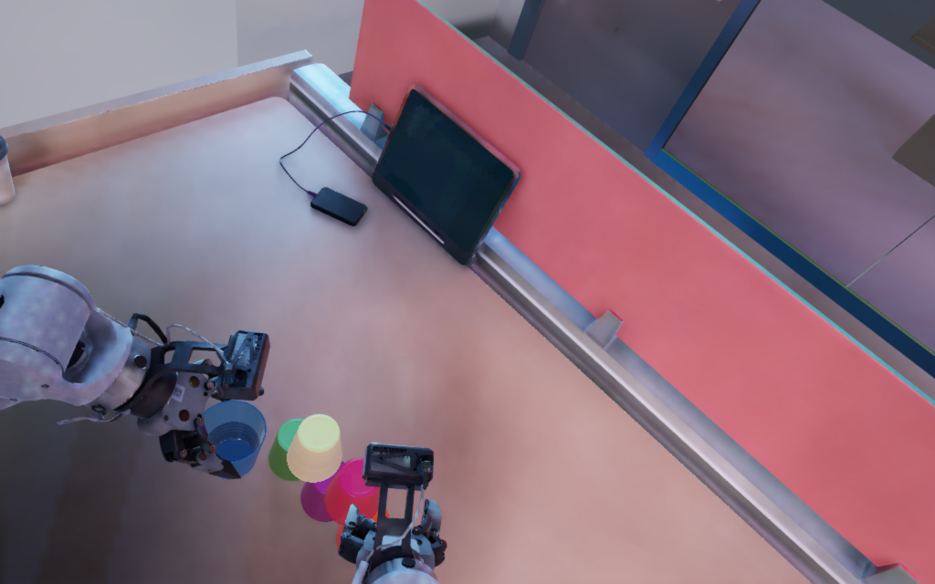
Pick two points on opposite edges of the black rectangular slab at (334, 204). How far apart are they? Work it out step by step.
Actual size: about 13.1 cm
Endpoints: (306, 191), (362, 217)
Apparent size = sqrt((362 - 306)^2 + (217 - 191)^2) = 62 px
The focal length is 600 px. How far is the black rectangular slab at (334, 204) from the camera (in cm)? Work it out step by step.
Distance from the camera = focal length * actual size / apparent size = 600 * 13.1 / 62 = 126.8 cm
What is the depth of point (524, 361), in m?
1.169
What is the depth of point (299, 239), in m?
1.202
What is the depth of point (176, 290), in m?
1.058
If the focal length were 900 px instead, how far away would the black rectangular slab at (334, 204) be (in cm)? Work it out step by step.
Distance from the camera = focal length * actual size / apparent size = 900 * 13.1 / 62 = 190.2 cm
